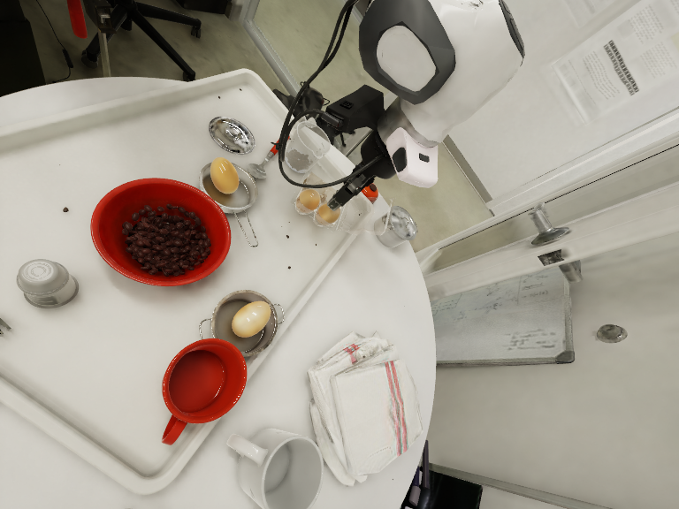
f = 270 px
Figure out the depth difference between the point at (x=589, y=506) and the closer grey shaker at (x=57, y=292)
A rough figure will do. Answer: 0.19 m
How much distance separates the camera from the white towels at (x=332, y=436)? A rough figure will do. Answer: 0.43 m
Tell me how far into the scene the swivel chair at (x=119, y=18) sits, measured from the camera. A rough figure will do. Answer: 1.18 m
